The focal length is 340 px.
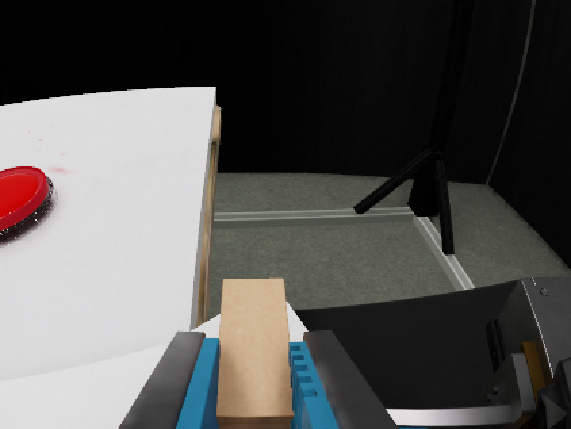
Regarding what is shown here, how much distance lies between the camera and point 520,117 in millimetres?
1456

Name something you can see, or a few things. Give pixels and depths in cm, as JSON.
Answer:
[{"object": "wooden block stamp", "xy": [253, 422], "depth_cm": 5.6}]

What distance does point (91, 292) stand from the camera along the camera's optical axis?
14.0 centimetres

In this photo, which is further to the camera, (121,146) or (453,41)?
(453,41)

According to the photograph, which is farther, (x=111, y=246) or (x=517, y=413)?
(x=111, y=246)

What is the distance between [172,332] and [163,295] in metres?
0.021

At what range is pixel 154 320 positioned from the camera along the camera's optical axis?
0.439ft

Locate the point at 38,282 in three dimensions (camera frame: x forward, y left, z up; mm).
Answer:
(139, 123, -36)

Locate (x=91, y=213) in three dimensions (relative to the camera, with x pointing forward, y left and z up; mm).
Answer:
(189, 119, 0)

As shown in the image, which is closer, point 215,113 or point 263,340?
point 263,340

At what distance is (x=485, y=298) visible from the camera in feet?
1.283

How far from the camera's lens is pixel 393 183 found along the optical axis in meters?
1.342

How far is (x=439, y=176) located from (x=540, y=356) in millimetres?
1279

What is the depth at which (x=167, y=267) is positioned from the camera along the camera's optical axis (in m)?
0.160

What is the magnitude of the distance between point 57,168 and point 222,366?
0.248 metres

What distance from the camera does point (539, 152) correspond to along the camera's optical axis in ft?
4.504

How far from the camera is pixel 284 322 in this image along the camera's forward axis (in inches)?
2.82

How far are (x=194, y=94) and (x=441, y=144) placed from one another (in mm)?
1145
